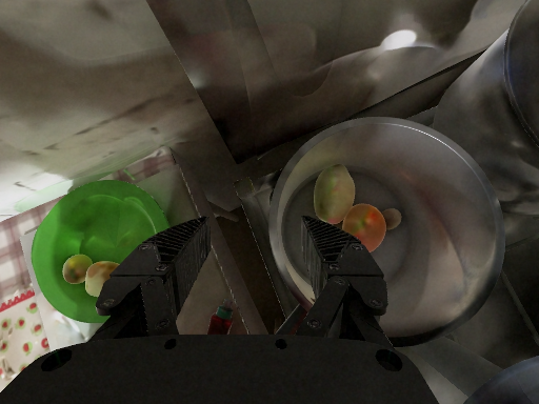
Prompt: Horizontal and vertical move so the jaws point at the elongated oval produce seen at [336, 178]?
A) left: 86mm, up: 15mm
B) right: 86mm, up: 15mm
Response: B) right: 86mm, up: 15mm

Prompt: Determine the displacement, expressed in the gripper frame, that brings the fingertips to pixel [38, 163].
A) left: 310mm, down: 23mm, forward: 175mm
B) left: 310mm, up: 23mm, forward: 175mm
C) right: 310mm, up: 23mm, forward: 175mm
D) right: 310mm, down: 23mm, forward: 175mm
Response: B) left: 310mm, up: 23mm, forward: 175mm

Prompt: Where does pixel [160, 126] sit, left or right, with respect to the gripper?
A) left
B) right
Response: A) left

